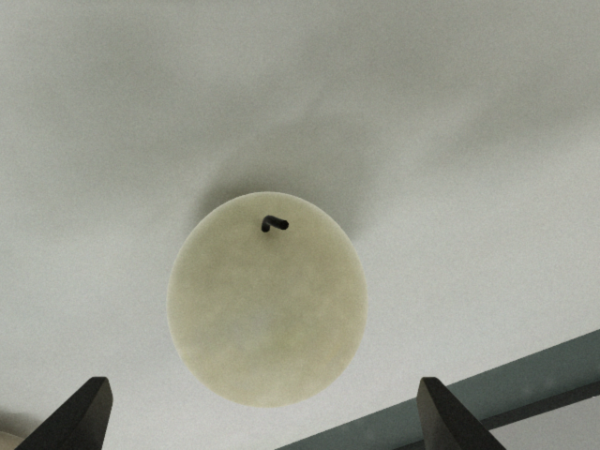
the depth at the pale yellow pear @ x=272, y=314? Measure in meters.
Around 0.123 meters.
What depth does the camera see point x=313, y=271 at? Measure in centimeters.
Around 12.6 centimeters.
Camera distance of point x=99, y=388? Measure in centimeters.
Around 11.2 centimeters.
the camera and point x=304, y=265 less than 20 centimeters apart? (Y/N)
Y.
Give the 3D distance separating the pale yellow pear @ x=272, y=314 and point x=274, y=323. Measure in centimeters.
Around 0.3 centimeters.
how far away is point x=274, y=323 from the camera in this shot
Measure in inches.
Around 4.9 inches.
